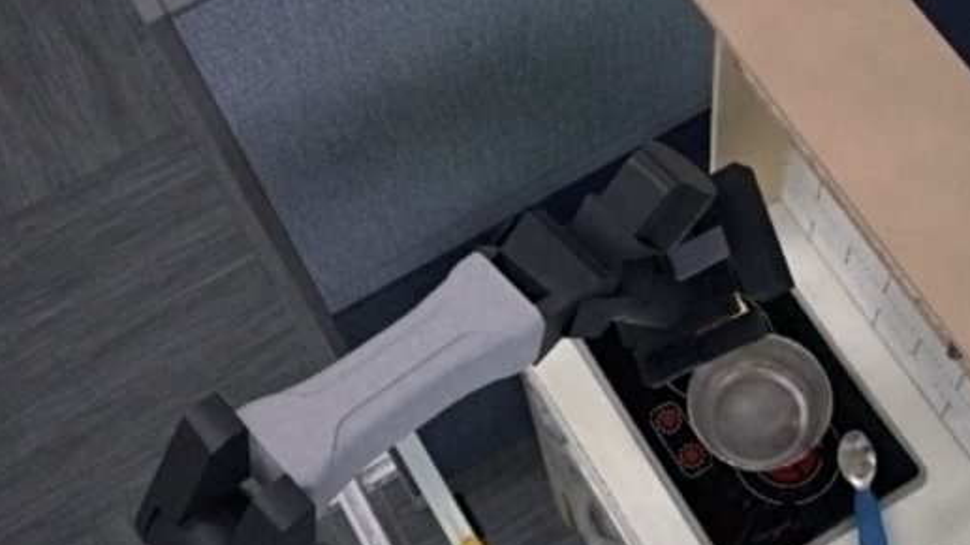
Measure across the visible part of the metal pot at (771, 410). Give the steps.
Real size ≈ 12.0 cm
Opposite edges: (699, 438), (826, 375)
Size in pixels = √((826 − 699)² + (438 − 375)²) = 142 px
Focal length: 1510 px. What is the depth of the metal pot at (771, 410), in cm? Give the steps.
Depth = focal length × real size / size in pixels = 1510 × 12.0 / 142 = 127.6 cm
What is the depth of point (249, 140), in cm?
122.8
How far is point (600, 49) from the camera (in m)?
1.390
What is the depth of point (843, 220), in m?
1.260
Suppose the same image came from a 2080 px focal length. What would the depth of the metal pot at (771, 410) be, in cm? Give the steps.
Depth = focal length × real size / size in pixels = 2080 × 12.0 / 142 = 175.8 cm
